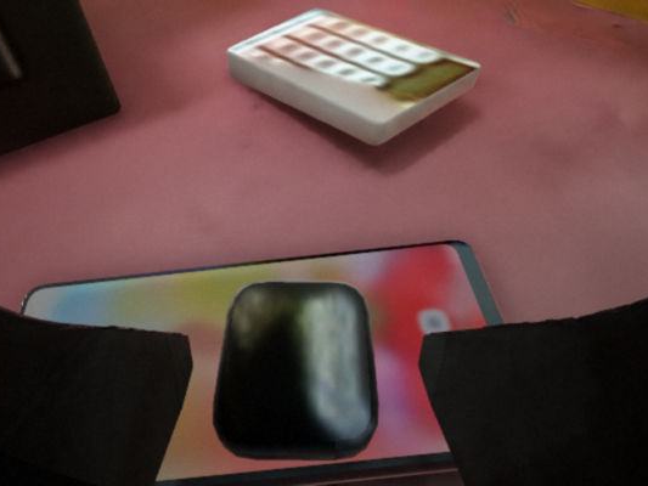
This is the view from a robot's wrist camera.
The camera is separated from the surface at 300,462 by 10.9 centimeters.
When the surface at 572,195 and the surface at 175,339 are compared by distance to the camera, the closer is the surface at 175,339.
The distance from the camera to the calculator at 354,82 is 19.5 centimeters.
